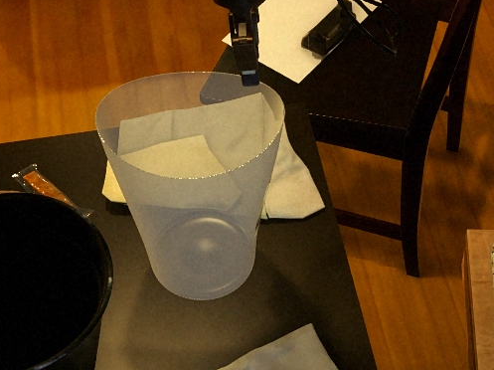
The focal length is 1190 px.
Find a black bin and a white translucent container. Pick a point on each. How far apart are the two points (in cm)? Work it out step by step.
Black bin: at (8, 269), depth ≈ 166.2 cm
White translucent container: at (201, 243), depth ≈ 165.0 cm
Difference in the image plane ≈ 27.1 cm
Depth difference = 166.2 - 165.0 = 1.2 cm
Distance = sqrt(difference in the image plane^2 + depth difference^2) = sqrt(27.1^2 + 1.2^2) = 27.1 cm
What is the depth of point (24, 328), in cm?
173.9
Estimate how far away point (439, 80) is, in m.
2.21
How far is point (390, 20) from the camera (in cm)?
255.1
